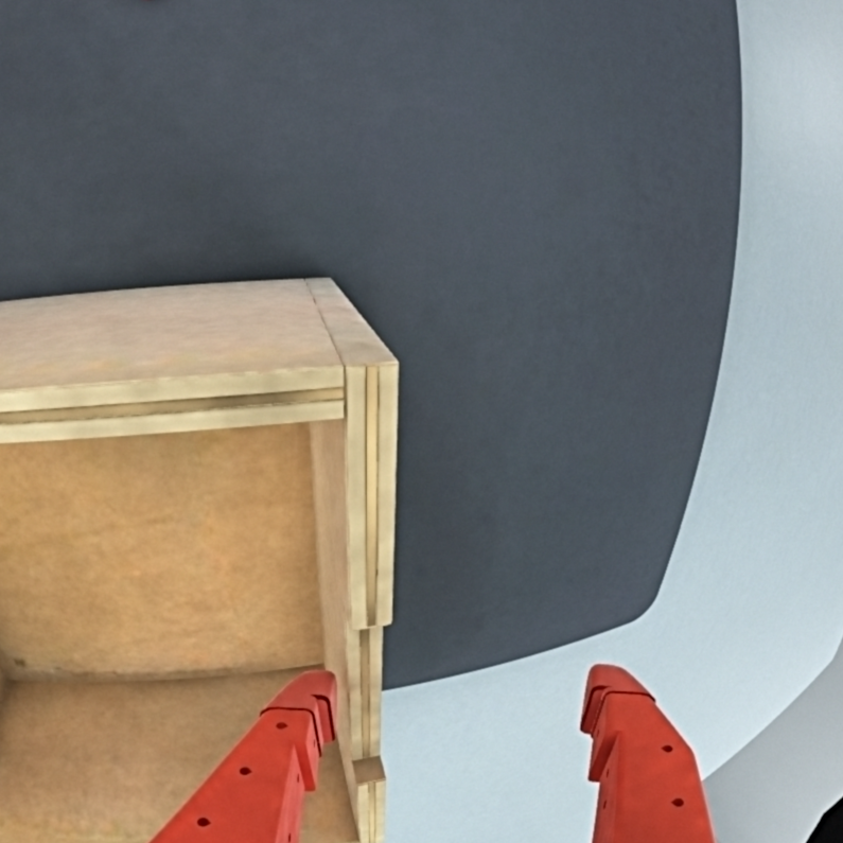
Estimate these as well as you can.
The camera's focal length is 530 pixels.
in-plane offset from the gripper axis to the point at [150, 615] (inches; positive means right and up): -2.8, -1.0
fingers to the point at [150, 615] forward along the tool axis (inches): 1.7
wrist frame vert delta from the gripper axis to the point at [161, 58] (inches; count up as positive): 4.5
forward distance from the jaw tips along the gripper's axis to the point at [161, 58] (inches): 1.7
